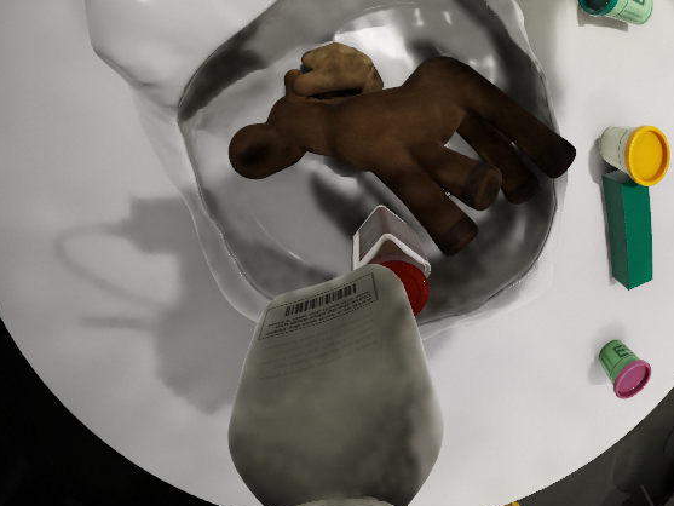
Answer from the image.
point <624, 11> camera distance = 225 millimetres
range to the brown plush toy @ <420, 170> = 250 millimetres
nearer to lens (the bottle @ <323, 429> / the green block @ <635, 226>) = the bottle
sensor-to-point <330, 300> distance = 131 millimetres
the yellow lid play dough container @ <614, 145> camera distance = 276 millimetres
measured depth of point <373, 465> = 72 millimetres
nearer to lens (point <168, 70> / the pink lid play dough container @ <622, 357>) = point <168, 70>
